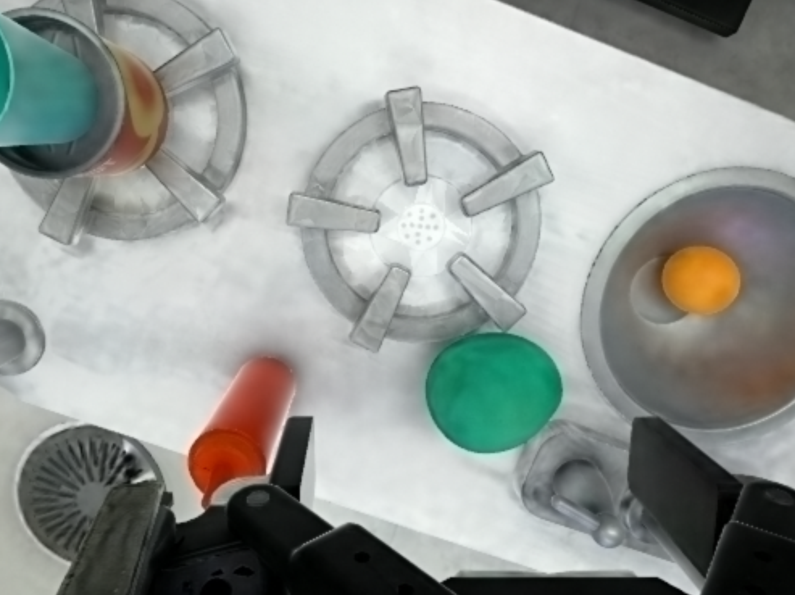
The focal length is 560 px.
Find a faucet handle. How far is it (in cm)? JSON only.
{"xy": [578, 479], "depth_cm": 31.0}
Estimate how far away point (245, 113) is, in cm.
30.1
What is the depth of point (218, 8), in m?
0.29
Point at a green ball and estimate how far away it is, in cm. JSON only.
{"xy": [515, 391], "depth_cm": 27.0}
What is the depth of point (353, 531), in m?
0.09
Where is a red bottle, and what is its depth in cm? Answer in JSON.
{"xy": [268, 392], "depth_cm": 28.6}
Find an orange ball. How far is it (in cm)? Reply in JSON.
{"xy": [694, 273], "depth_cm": 34.8}
